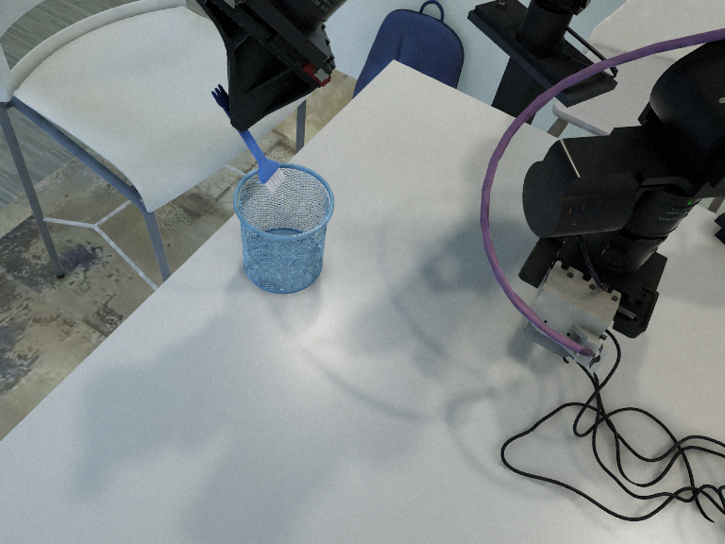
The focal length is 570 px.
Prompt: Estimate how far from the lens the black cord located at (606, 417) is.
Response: 516mm

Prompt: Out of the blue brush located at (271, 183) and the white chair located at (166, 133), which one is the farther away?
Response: the white chair

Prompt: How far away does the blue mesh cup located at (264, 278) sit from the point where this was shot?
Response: 564mm

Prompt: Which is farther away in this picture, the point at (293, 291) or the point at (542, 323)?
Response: the point at (293, 291)

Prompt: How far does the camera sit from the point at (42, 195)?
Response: 1885mm

